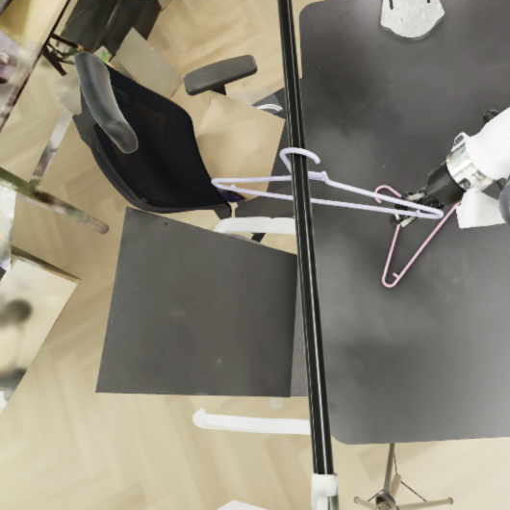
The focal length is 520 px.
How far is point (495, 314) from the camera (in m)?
1.271
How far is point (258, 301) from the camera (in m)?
1.561
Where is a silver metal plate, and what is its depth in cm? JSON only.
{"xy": [412, 6], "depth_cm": 158.6}
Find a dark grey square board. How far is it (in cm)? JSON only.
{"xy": [197, 329], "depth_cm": 138.9}
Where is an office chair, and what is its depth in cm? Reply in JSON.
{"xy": [119, 117], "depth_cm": 123.9}
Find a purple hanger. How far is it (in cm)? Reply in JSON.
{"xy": [320, 176], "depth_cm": 74.0}
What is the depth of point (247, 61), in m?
1.790
